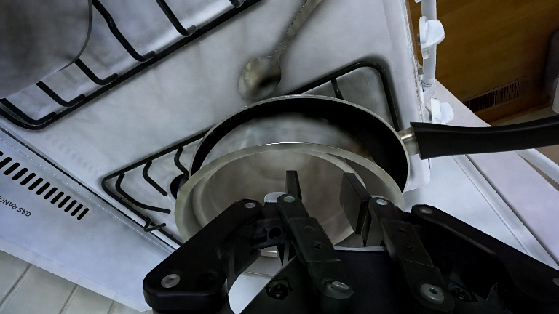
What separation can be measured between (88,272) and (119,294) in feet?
0.233

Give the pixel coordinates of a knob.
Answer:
(441,114)

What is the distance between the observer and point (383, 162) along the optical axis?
332 mm

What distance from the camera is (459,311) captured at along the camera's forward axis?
73mm

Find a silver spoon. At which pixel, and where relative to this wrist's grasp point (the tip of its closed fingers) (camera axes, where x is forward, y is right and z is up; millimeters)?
(261,85), offset (117, -45, 99)

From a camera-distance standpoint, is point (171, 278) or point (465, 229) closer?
point (171, 278)

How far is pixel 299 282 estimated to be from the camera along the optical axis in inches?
3.13

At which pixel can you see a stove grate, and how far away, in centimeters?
(74, 103), 30.6 centimeters

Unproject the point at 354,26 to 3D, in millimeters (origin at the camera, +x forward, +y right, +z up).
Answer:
(267, 78, 135)

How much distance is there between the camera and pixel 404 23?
27.0 centimetres

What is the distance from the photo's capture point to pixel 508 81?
1298 mm

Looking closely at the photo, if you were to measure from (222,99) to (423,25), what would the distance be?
0.257 metres

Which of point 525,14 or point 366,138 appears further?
point 525,14

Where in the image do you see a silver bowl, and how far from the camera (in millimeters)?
[357, 157], 190 millimeters

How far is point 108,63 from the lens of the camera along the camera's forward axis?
12.43 inches

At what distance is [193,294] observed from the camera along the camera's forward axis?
0.231 feet

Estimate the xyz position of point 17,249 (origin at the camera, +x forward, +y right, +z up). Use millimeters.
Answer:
(355, -359, -127)

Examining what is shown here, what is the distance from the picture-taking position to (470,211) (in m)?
0.440

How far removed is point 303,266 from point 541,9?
163.1cm

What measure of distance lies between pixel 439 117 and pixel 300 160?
0.221 meters
